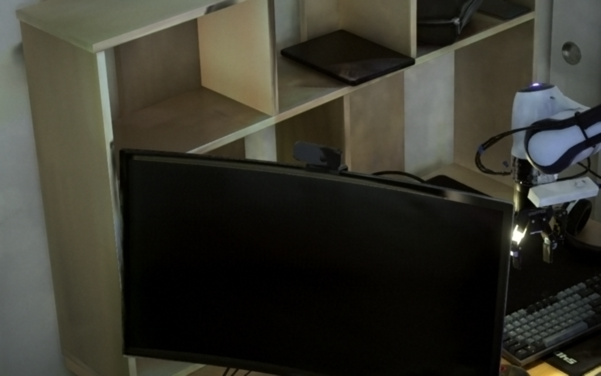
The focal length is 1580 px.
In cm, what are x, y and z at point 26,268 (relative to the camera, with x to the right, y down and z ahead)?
(-55.3, 16.2, 319.7)

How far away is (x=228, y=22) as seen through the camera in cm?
315.2

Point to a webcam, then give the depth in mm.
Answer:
(306, 150), 2796 mm

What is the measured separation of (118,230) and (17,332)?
0.425 m

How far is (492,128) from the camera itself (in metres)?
3.840

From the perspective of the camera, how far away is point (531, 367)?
3.204 m

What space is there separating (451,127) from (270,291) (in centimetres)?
121.0

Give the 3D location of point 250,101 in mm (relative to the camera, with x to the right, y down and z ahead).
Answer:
(-101, -173, 3185)

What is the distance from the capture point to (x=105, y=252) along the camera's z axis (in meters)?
3.010

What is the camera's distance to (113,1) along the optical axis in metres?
2.969

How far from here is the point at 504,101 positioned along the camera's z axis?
3.778 m

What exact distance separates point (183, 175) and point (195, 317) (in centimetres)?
28.5

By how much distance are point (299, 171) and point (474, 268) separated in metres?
0.356

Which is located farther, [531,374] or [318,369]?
[531,374]

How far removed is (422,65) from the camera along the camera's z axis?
12.618 ft

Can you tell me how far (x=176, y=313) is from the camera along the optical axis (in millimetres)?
2983

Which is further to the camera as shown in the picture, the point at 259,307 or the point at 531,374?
the point at 531,374

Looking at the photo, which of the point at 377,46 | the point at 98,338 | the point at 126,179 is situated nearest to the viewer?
the point at 126,179

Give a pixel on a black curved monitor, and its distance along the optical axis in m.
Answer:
[206,225], 2.906 m
